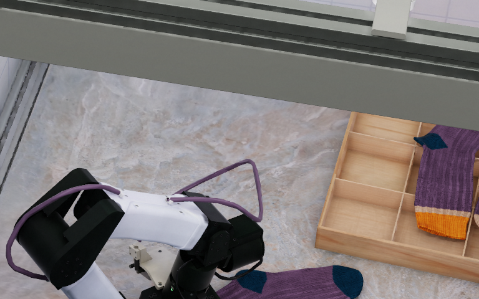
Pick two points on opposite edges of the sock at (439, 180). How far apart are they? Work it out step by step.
True span ≈ 8.5 cm
Endpoints: (418, 178), (473, 185)
Span in the image = √((473 - 418)² + (185 - 178)²) = 55 px
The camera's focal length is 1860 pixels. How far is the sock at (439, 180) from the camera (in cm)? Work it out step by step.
Distance from the camera = focal length × true span / span in the image = 1860 × 8.5 / 55 = 287.5 cm
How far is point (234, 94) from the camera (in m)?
3.075
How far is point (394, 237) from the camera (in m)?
2.844
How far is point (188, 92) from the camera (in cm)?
307.2
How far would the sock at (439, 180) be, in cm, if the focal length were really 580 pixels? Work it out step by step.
Distance from the camera = focal length × true span / span in the image = 580 × 8.5 / 55 = 89.6 cm
